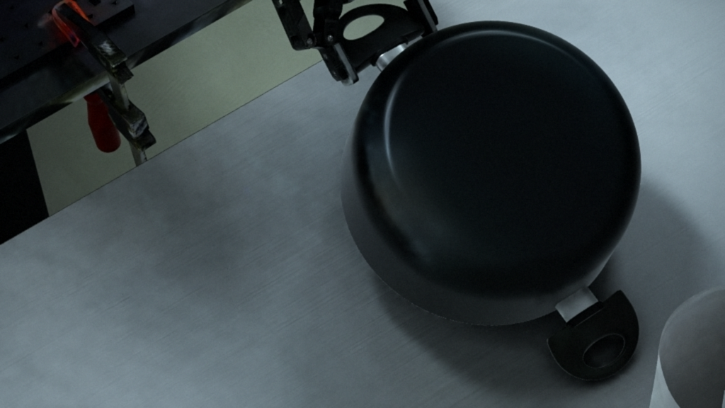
nearer to lens (the point at x=490, y=294 / the point at x=82, y=171) = The point at x=490, y=294.
the black pot at x=526, y=153 depth (from camera) = 7.5 feet.
distance camera to the point at x=352, y=42 = 7.8 feet.
dist the point at x=542, y=64 to the black pot at x=526, y=153 = 0.3 feet.
depth of the point at x=542, y=64 = 7.6 feet.
measured depth of the point at x=335, y=23 = 7.7 feet.
depth of the point at x=531, y=47 = 7.6 feet.
lens-to-point at x=156, y=360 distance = 7.8 feet.
